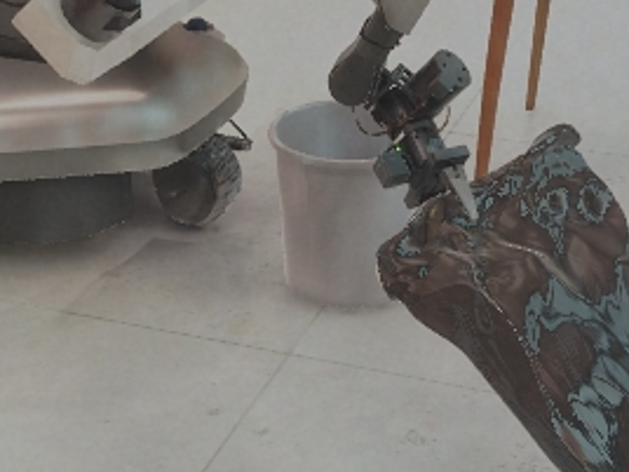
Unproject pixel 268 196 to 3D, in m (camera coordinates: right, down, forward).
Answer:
(-0.075, -0.065, 2.787)

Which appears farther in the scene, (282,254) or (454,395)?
(282,254)

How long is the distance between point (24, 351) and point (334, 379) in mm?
436

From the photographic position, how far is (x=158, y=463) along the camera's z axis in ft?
6.922

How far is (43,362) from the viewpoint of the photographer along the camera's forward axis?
2324mm

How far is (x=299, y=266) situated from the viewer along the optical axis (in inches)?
96.68

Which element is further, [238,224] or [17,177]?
[238,224]

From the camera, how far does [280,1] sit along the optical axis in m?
3.623

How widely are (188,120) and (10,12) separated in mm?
325

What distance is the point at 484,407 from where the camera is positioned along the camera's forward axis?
7.301 ft

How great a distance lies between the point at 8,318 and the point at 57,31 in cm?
48.6

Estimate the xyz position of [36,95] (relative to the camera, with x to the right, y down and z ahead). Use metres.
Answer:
(-0.402, -0.204, 2.454)

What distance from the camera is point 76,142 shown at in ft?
7.969

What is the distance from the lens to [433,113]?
2.112 meters

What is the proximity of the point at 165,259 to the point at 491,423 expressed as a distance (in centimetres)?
64.0

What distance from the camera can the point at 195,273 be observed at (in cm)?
255.2

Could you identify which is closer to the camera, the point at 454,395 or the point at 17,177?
the point at 454,395

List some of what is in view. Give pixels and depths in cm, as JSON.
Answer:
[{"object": "dark crumpled material", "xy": [571, 306], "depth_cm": 197.5}]
